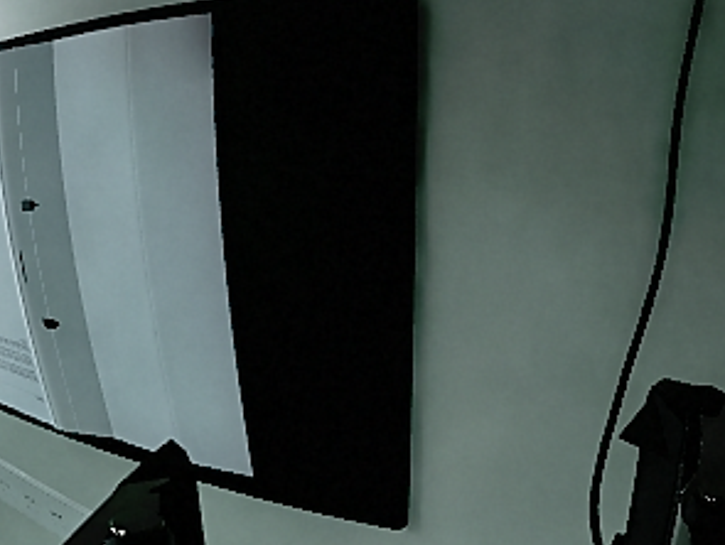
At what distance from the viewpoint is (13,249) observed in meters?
0.371

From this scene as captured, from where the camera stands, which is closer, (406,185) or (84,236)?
(406,185)

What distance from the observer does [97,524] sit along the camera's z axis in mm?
82

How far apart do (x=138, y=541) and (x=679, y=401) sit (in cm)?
8.5

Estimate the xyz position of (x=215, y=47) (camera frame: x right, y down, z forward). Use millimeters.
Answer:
(-80, -120, 287)

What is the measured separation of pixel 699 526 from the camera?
0.199 ft

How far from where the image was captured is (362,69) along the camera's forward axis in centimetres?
26.7

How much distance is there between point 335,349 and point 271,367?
46 millimetres

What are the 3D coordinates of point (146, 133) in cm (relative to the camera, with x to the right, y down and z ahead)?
(-12.6, -8.0, 31.4)

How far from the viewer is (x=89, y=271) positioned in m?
0.365

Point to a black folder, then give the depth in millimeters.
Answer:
(170, 138), 310 millimeters

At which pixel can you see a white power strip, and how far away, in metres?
(23, 489), 0.510 metres

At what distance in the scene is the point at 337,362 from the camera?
1.067ft

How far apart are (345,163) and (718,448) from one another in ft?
0.774

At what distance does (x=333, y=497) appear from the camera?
36.3 centimetres

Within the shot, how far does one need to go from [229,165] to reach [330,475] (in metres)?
0.202

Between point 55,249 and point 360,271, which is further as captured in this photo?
point 55,249

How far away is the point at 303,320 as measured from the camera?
323mm

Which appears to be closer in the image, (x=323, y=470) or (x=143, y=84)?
(x=143, y=84)
